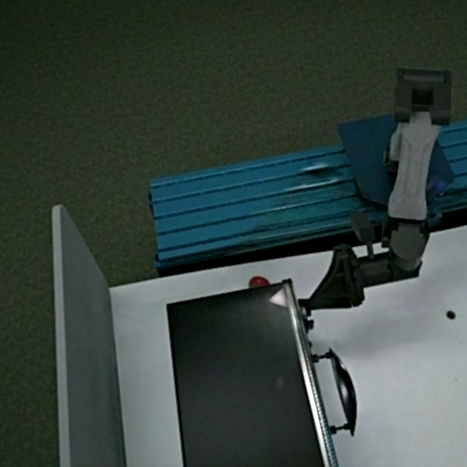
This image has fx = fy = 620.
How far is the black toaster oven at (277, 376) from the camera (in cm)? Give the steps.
Real size: about 27.6 cm
Opposite edges: (174, 387), (346, 369)
Size in pixels = sqrt((346 - 174)^2 + (387 - 369)^2) = 173 px
Depth = focal length * real size / size in pixels = 620 * 27.6 / 173 = 98.9 cm
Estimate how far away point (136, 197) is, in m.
2.197
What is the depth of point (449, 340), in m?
1.233
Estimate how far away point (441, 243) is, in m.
1.361
